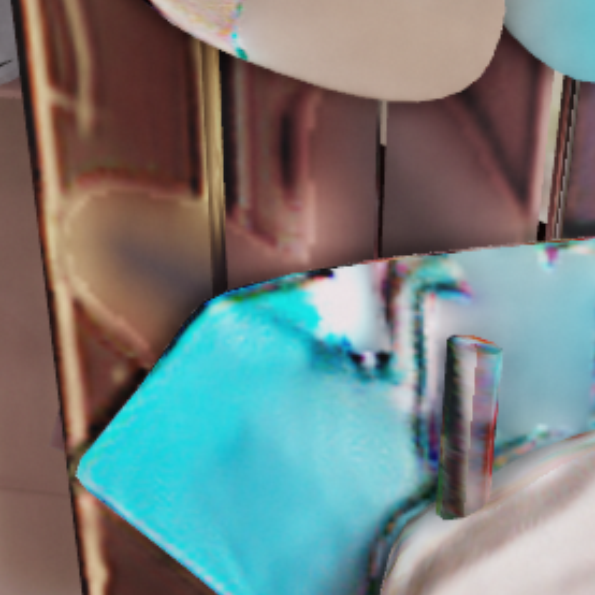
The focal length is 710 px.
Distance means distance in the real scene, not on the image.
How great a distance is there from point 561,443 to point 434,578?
61 millimetres

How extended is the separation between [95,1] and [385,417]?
0.524 ft

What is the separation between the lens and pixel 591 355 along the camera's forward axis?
223 millimetres

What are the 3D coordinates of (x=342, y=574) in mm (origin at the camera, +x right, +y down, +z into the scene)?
(17, 103, 256)

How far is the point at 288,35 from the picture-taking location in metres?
0.22

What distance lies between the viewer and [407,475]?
0.24 m

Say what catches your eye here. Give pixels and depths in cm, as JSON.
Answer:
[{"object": "flat turquoise sheet", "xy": [243, 394], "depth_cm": 24.5}, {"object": "small cylinder", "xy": [471, 402], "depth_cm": 21.4}]

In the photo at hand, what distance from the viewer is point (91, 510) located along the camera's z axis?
28.2 cm

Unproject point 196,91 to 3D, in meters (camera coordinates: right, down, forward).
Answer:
(-0.030, -0.064, 0.236)

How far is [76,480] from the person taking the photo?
281mm

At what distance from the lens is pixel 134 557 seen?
0.928 ft

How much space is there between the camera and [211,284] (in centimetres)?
24.9

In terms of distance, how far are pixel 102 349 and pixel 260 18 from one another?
0.410 ft

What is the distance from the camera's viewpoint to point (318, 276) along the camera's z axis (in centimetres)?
23.0

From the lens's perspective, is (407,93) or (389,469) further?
(389,469)

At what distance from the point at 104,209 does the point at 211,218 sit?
0.121 ft
